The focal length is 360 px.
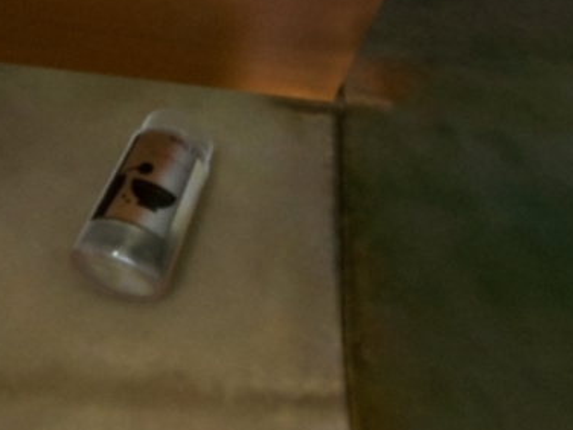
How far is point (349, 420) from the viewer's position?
154mm

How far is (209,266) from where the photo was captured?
0.177 metres

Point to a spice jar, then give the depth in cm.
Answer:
(131, 240), 12.5 cm

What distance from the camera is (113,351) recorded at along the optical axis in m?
0.137

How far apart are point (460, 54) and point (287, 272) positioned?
0.907 ft

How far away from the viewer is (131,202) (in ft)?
0.440

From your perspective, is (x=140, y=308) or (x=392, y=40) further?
(x=392, y=40)

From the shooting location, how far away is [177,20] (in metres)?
0.216

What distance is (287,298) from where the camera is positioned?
0.181 metres

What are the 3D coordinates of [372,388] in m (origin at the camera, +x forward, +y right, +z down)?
(0.162, 0.033, 0.076)

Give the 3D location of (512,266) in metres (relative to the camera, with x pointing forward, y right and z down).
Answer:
(0.231, 0.115, 0.031)

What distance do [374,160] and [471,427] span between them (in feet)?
0.495

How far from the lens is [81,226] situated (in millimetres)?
165

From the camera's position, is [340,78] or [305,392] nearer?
[305,392]

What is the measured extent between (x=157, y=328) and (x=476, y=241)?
0.184 meters

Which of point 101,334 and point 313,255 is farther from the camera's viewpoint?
point 313,255

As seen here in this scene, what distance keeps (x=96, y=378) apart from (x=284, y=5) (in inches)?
8.80

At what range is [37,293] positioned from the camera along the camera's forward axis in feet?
0.455
